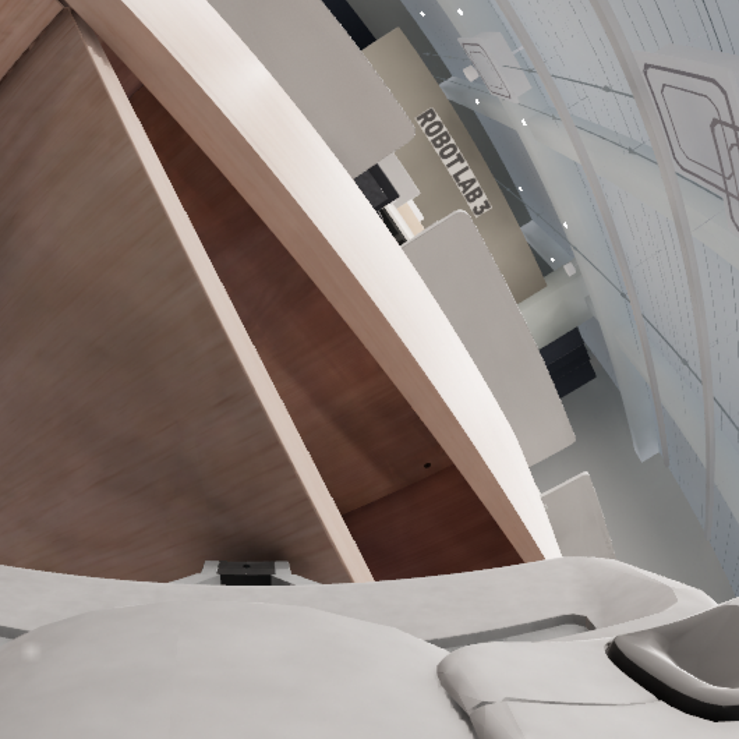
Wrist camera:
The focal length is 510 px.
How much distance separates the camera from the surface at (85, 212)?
17.9cm
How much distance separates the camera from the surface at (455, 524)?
91.1cm
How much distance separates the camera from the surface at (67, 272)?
18.3cm
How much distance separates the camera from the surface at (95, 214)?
17.8cm
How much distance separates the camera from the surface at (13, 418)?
19.9cm
